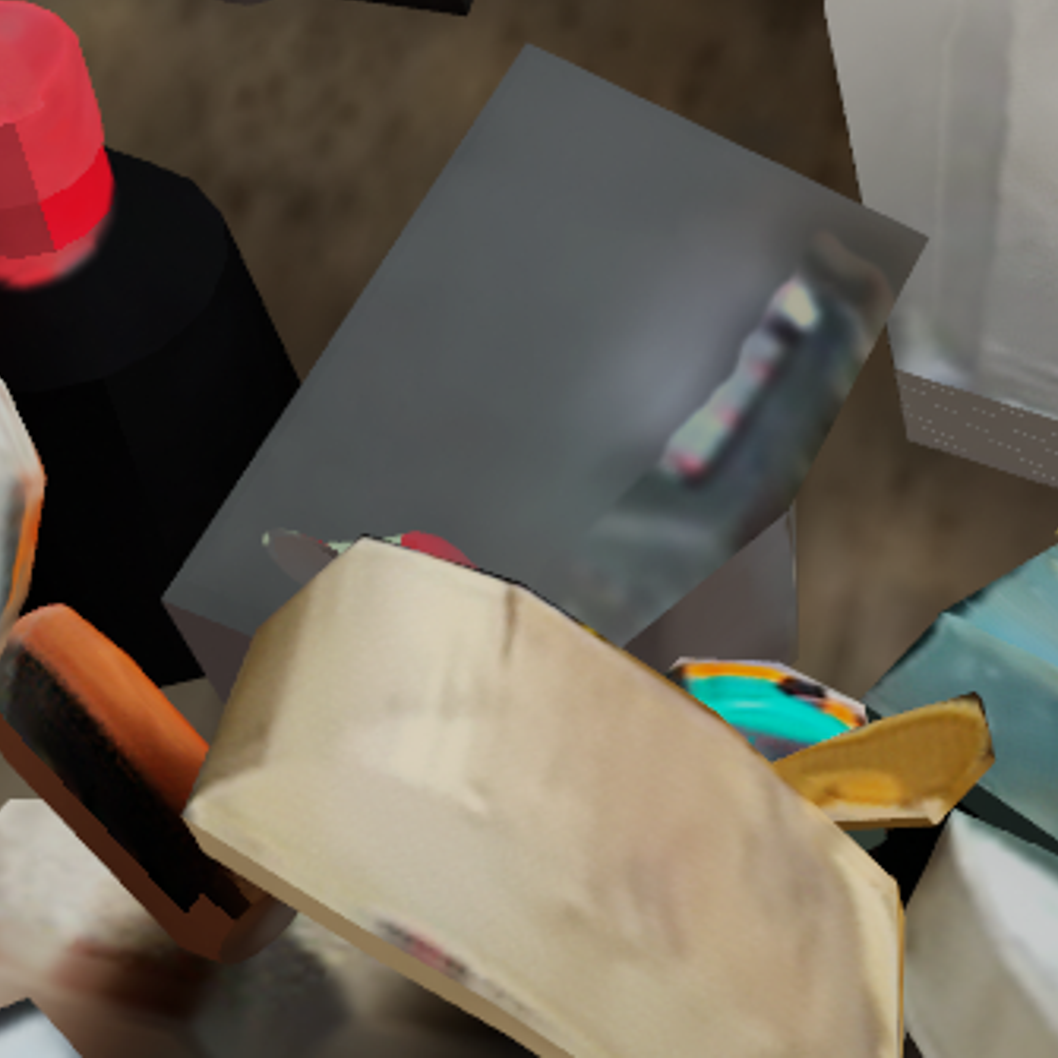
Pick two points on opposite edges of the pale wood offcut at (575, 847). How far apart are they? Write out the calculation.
True size ≈ 7.4 cm
Edges: (473, 1014), (676, 685)
Size in pixels = √((676 - 473)² + (1014 - 685)²) = 387 px
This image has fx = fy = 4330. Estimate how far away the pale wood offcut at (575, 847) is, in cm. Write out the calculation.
Depth = focal length × true size / size in pixels = 4330 × 7.4 / 387 = 82.8 cm
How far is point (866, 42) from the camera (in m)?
1.057
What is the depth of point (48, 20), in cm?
95.2
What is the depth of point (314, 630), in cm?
84.3
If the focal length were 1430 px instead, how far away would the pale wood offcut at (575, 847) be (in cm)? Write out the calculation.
Depth = focal length × true size / size in pixels = 1430 × 7.4 / 387 = 27.3 cm
